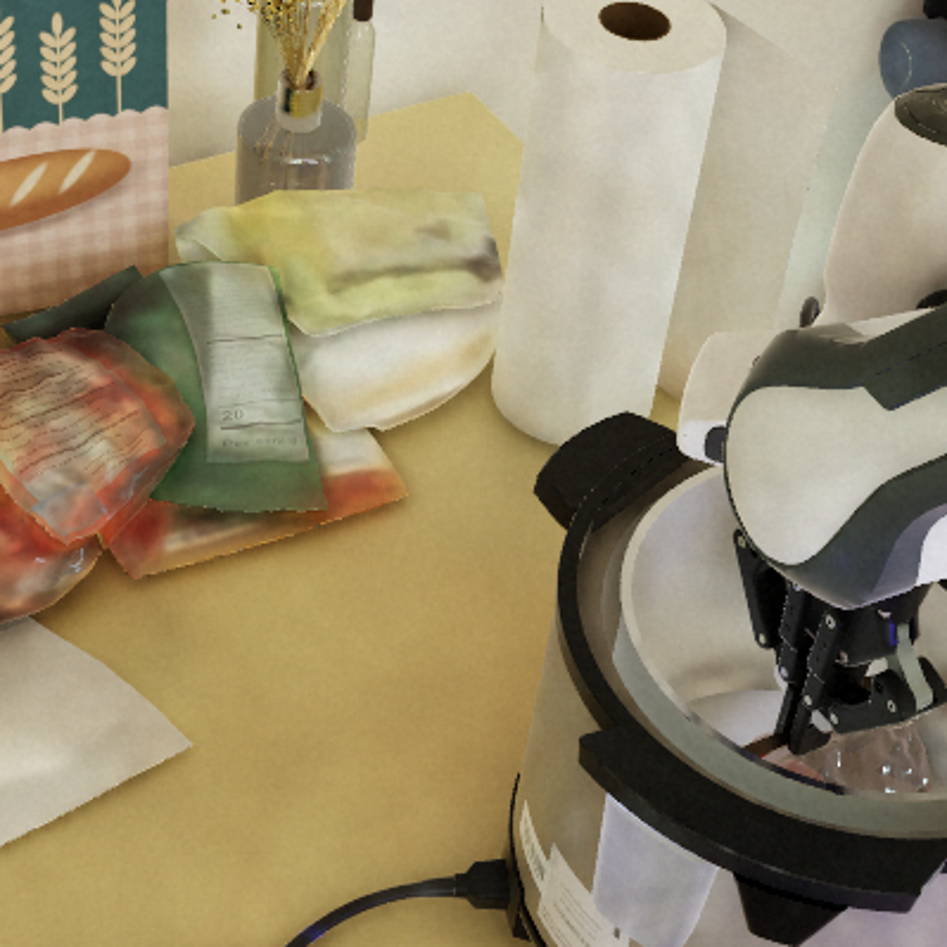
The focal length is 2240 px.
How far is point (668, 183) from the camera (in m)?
1.278
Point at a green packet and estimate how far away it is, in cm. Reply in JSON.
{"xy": [236, 471], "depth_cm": 132.4}
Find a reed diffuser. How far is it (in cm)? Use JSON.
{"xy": [283, 153], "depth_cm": 146.2}
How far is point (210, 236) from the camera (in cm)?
141.9
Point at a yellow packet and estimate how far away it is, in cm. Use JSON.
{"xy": [414, 245], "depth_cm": 144.8}
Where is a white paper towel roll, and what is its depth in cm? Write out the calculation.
Pixel: (675, 174)
Endpoints: (517, 198), (794, 236)
Size in pixels = √((794 - 517)² + (236 - 198)²) = 280 px
Physical size ≈ 16.4 cm
Depth = focal length · physical size / size in pixels = 2240 · 16.4 / 280 = 131.2 cm
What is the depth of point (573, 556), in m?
1.014
